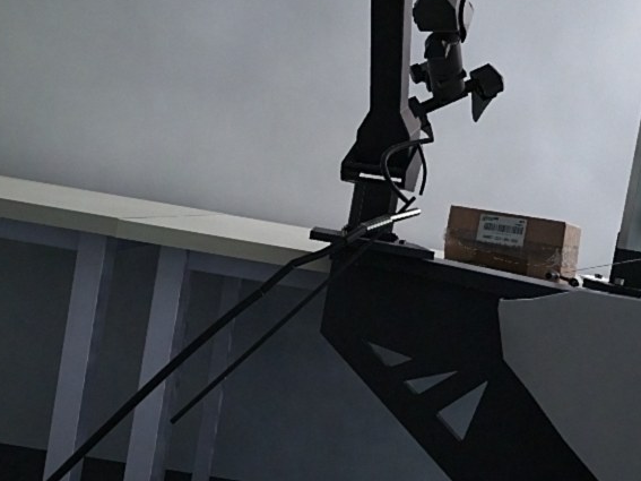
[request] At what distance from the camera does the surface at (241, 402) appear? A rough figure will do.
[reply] About 1.4 m
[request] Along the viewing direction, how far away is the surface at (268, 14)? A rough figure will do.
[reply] About 1.3 m
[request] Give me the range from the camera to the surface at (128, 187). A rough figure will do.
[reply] About 1.3 m
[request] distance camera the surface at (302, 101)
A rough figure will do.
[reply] About 1.3 m
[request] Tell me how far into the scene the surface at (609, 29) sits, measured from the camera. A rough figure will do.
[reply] About 1.3 m
